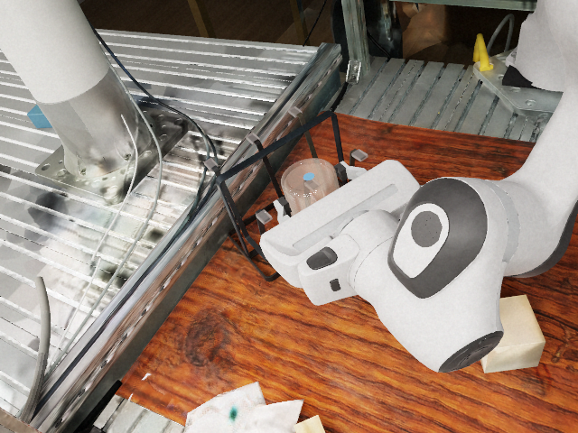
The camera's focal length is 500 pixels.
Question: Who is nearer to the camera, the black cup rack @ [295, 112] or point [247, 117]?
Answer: the black cup rack @ [295, 112]

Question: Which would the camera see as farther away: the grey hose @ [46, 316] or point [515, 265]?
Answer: the grey hose @ [46, 316]

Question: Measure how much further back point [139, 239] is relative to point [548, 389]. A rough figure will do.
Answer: 0.20 m

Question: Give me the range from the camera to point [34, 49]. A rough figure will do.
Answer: 0.71 m

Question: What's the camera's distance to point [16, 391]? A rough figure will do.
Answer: 0.62 m

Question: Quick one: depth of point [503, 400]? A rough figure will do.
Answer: 0.56 m

